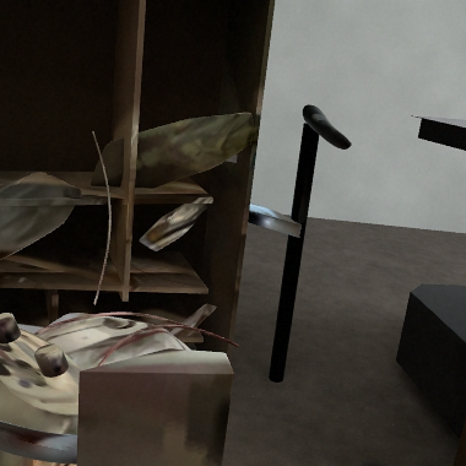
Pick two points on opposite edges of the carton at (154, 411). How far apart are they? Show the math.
Actual size ≈ 12.3 cm
Edge pixels: (78, 411), (229, 411)
Size in pixels = 229 - 78 = 151 px
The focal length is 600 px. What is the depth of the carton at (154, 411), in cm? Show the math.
Depth = focal length * actual size / size in pixels = 600 * 12.3 / 151 = 48.9 cm
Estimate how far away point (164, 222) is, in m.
1.286
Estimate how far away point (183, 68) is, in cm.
142.2
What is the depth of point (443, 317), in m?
1.459
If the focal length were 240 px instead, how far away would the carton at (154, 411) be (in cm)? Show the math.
Depth = focal length * actual size / size in pixels = 240 * 12.3 / 151 = 19.5 cm
